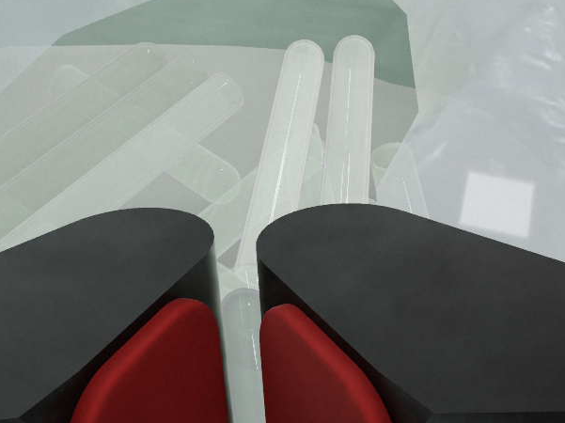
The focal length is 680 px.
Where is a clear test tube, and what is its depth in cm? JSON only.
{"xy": [277, 186], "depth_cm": 15.5}
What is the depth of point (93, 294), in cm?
8.3
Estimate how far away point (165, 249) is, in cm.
9.3
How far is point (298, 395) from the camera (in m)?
0.082
